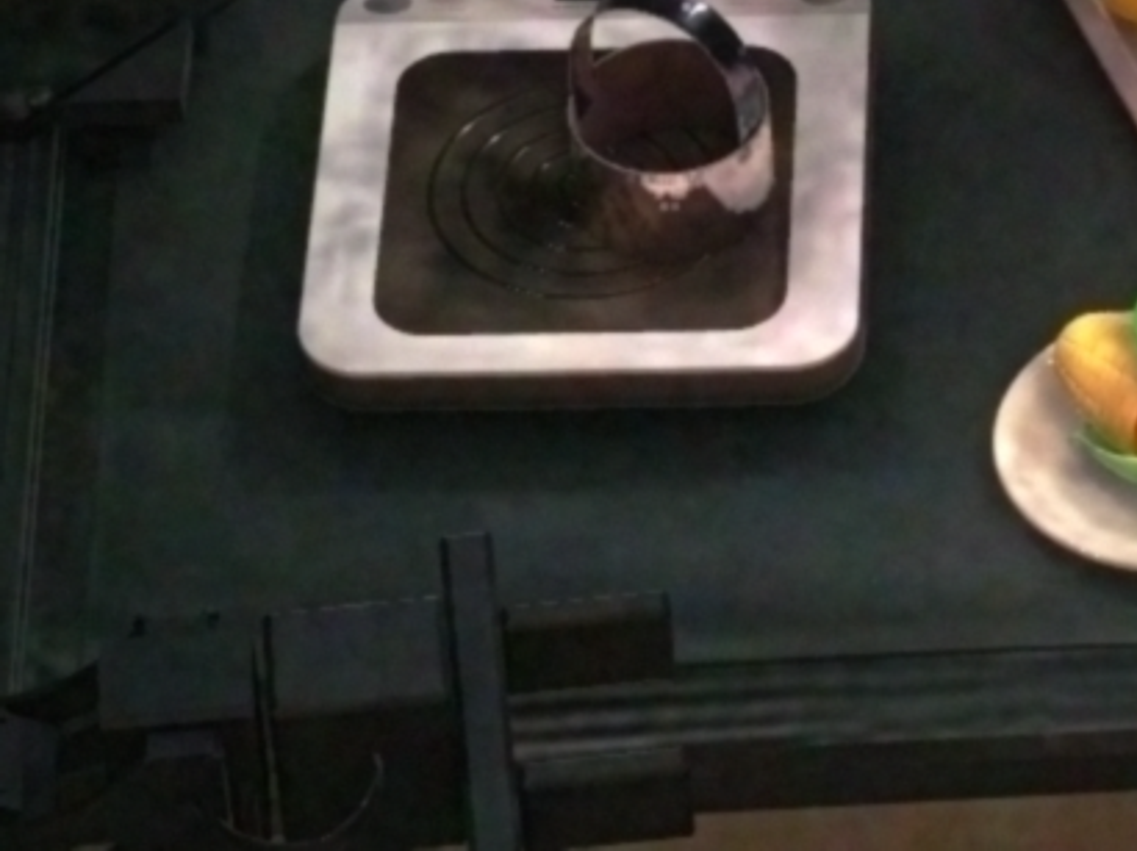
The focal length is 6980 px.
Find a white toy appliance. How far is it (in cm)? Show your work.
Position in the image: (472, 84)
Edge pixels: (316, 181), (870, 181)
Size in the image = 870 - 316 = 554 px
Real size: about 15.5 cm
Distance from the camera = focal length * real size / size in the image = 6980 * 15.5 / 554 = 195.3 cm
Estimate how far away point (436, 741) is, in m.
1.523
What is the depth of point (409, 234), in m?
1.931
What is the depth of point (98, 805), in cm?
150.8
